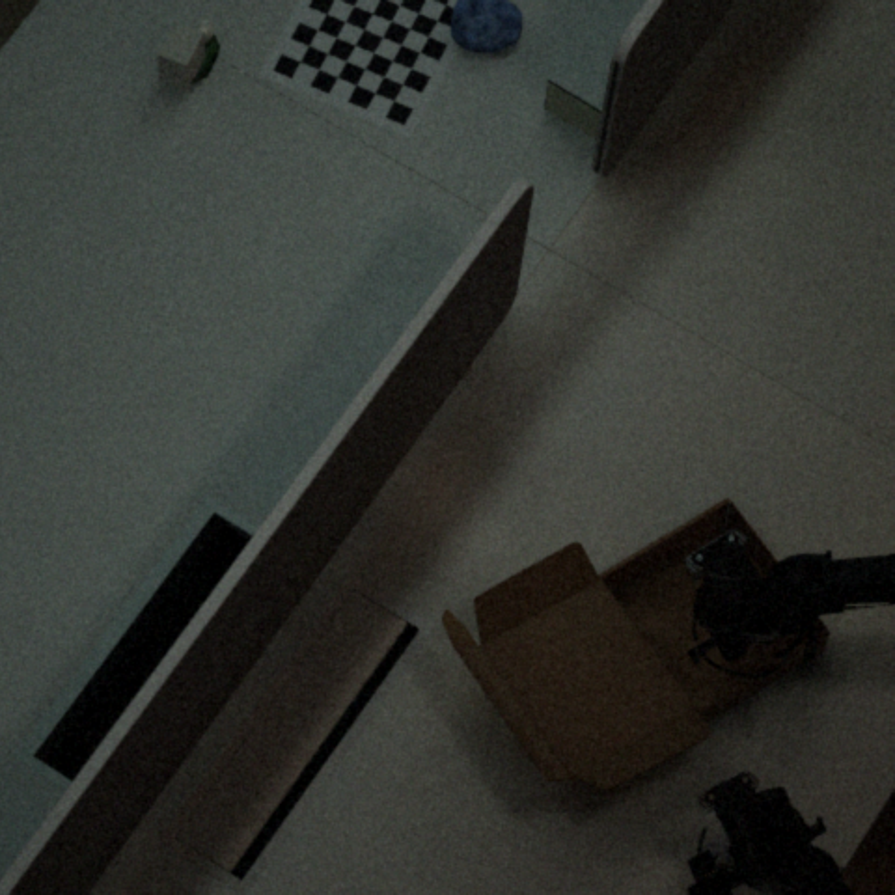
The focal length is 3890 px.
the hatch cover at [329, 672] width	8 centimeters
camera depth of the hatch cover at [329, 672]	453 centimeters
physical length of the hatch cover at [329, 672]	37 centimeters
